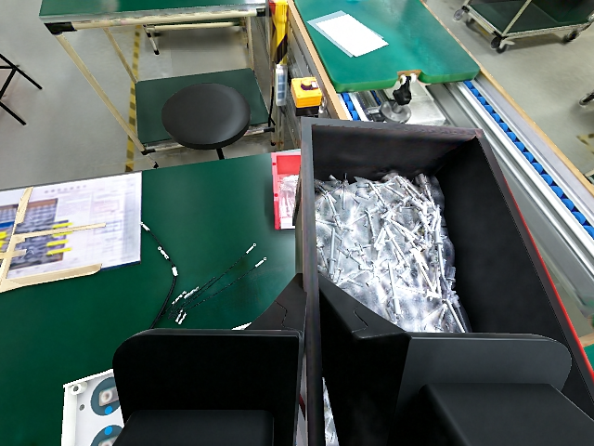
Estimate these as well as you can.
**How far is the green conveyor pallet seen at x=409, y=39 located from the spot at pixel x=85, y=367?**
117.8 cm

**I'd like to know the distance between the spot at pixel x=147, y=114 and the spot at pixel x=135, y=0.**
65.9 cm

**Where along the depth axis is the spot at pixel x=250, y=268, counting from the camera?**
45.1 cm

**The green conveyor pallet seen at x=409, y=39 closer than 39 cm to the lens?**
no

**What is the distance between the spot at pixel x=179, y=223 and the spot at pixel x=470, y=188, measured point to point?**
48.7 cm

